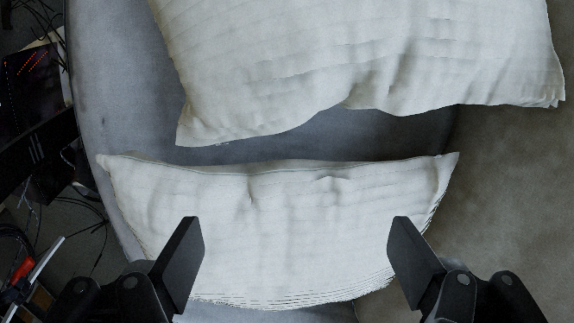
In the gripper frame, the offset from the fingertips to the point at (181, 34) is 7 cm to the left, 10 cm up and 6 cm forward.
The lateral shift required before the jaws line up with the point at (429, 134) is 21 cm to the right.
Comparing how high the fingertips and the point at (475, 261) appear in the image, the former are higher.
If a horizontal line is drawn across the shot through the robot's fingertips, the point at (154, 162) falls above it.
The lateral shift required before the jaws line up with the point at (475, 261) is 26 cm to the right.
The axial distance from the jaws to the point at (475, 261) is 8 cm.
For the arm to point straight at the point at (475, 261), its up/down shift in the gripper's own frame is 14 cm down.
